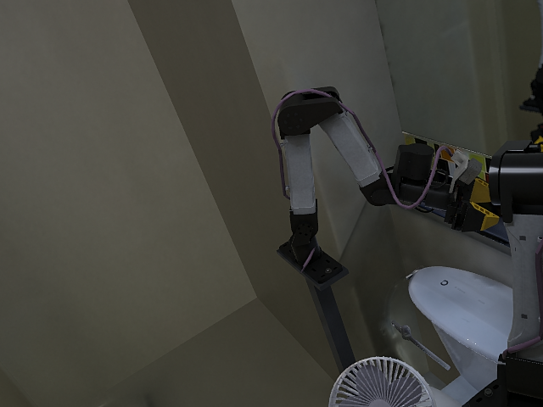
* **depth of the spot at [537, 328]:** 62.5 cm
* **depth of the small white fan @ [404, 396]:** 103.3 cm
* **depth of the spot at [505, 88]:** 104.0 cm
